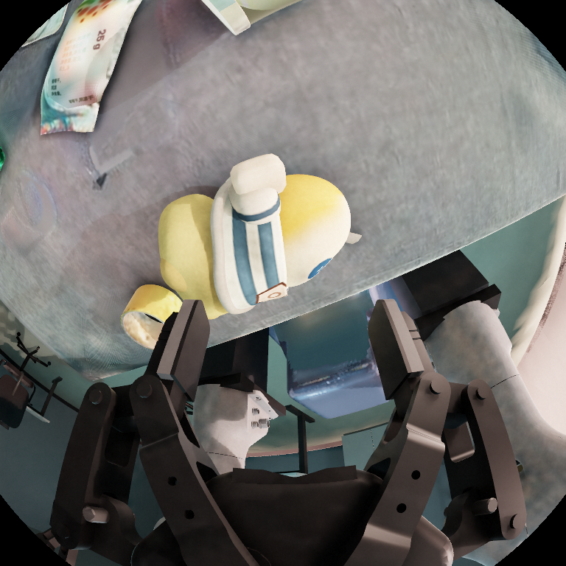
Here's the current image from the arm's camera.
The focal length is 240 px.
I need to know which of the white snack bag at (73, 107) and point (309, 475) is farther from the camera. The white snack bag at (73, 107) is farther.
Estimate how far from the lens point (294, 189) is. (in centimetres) Around 16.1 cm.
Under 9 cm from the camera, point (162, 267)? No.
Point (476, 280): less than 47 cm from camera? Yes.
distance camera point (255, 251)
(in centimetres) I'd estimate 15.3 cm.
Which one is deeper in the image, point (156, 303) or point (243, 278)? Farther: point (156, 303)
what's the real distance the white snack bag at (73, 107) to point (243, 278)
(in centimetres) Approximately 26.2 cm.
